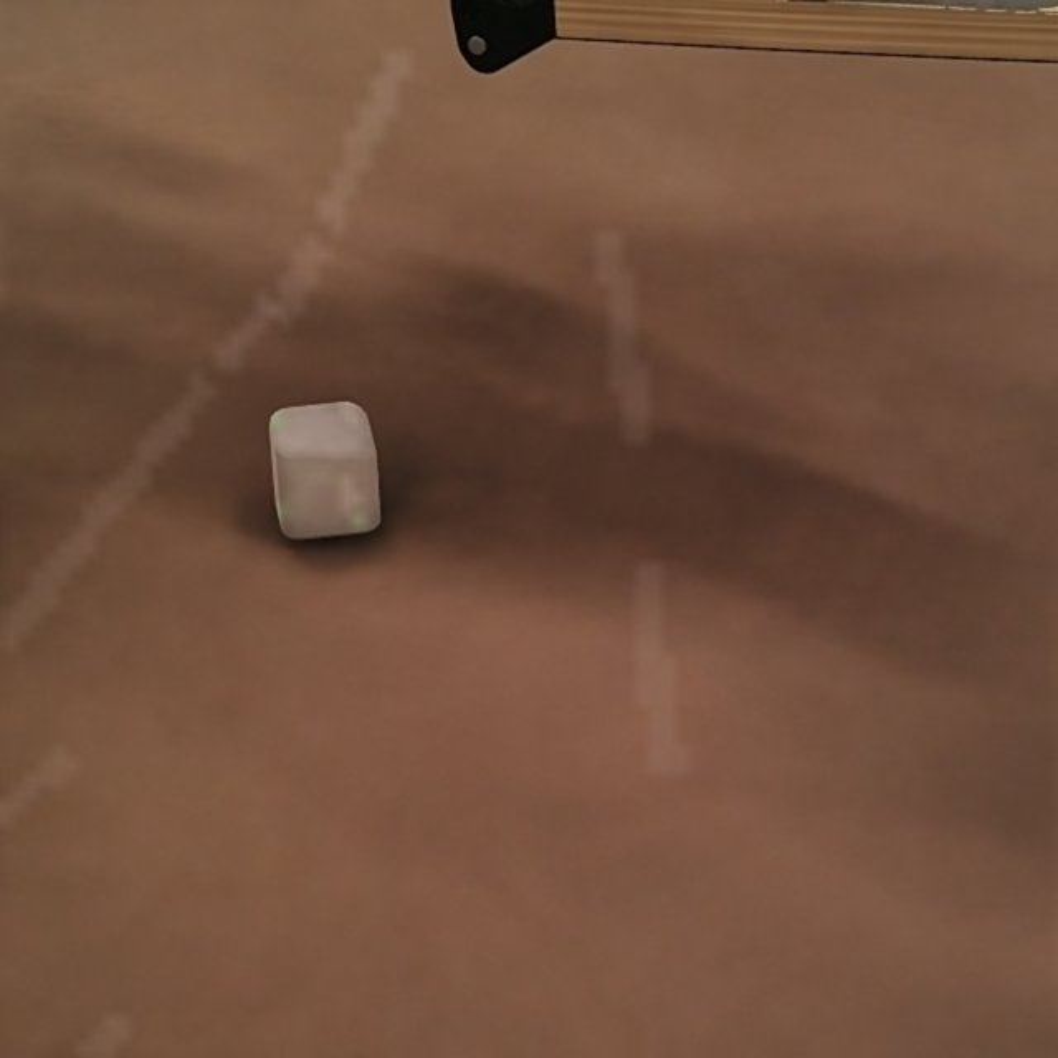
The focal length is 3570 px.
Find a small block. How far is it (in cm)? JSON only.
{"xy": [311, 467], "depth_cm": 87.8}
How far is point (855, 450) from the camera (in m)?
0.923
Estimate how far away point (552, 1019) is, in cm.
71.2
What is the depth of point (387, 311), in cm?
100.8
